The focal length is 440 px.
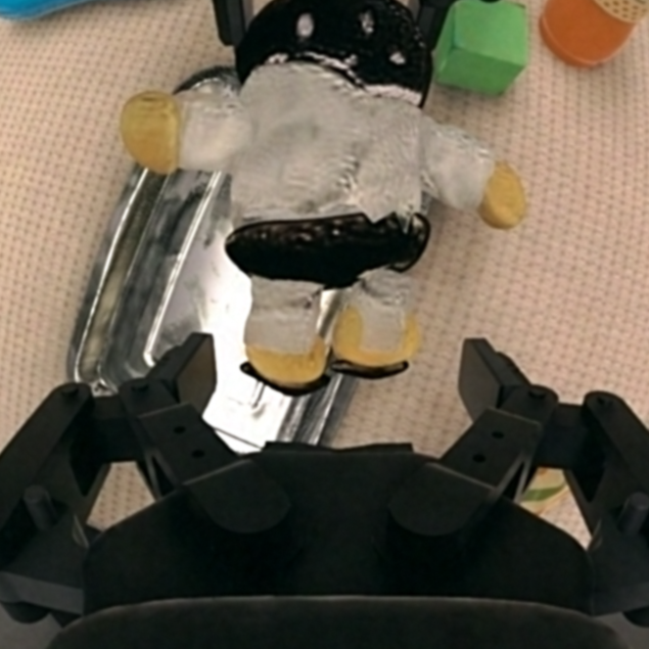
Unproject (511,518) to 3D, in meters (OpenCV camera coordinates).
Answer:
(0.031, 0.034, 0.065)

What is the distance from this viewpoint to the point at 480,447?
76mm

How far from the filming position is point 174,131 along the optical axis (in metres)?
0.14

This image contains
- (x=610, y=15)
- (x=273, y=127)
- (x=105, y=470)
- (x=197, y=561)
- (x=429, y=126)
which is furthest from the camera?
(x=610, y=15)

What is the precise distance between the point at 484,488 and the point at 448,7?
0.562 feet

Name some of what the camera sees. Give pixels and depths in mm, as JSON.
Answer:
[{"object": "plush doll", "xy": [313, 81], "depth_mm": 133}]

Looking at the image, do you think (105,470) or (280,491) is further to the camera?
(105,470)

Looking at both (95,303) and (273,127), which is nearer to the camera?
(273,127)

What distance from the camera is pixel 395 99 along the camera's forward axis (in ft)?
0.47

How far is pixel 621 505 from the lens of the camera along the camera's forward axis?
72 mm

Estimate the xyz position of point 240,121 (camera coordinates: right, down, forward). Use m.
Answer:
(-0.033, -0.075, 0.149)

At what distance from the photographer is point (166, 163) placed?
150mm

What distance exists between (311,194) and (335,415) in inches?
6.44

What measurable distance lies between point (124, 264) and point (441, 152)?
0.712 ft

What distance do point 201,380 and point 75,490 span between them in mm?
56

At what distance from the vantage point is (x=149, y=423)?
3.24 inches

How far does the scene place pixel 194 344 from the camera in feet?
0.44

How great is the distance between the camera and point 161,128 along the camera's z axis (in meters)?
0.14
